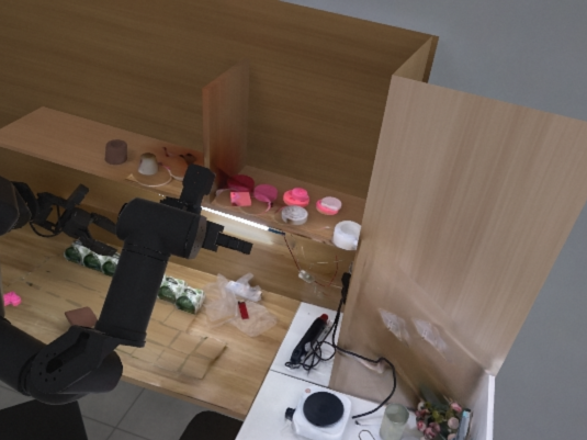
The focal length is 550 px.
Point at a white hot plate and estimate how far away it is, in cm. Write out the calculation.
Location: (318, 417)
Endpoints: (287, 407), (345, 427)
Size in the image = √((345 - 287)² + (427 - 407)²) = 61 px
True size ≈ 15.8 cm
Distance = focal length · true size / size in the image = 550 · 15.8 / 61 = 142.5 cm
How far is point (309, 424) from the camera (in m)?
1.401
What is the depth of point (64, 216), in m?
1.625
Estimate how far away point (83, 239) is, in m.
1.621
